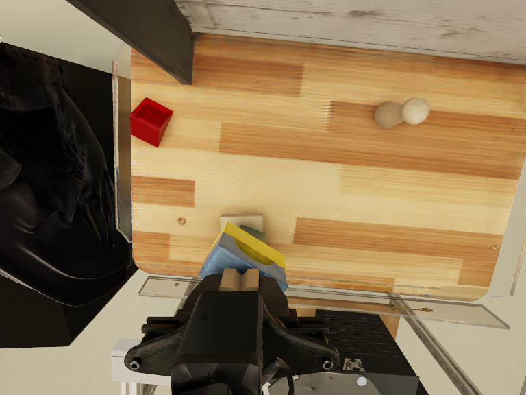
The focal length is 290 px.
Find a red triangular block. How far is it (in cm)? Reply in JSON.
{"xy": [149, 119], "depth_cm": 27.0}
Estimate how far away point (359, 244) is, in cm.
31.4
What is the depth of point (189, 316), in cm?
15.1
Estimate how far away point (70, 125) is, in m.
0.391
